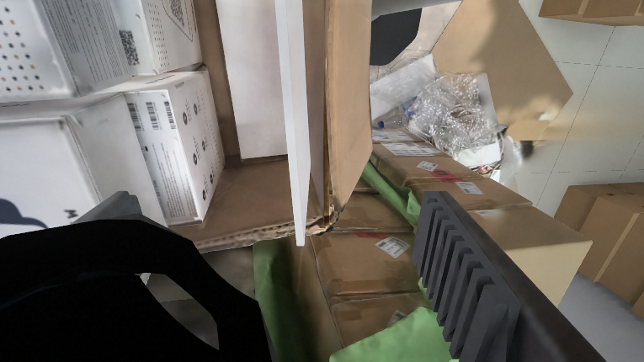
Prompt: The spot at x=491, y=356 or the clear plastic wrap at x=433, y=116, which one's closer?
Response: Looks like the spot at x=491, y=356.

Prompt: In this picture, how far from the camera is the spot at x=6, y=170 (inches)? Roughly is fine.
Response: Depth: 6 inches.

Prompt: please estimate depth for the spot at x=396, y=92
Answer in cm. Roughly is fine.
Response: 131 centimetres or so.

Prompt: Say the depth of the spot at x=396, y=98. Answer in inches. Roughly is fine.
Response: I'd estimate 52 inches.

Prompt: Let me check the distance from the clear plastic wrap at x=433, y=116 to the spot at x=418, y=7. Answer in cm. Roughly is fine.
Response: They're about 59 centimetres apart.

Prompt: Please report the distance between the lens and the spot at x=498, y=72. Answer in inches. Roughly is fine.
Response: Maybe 55 inches.

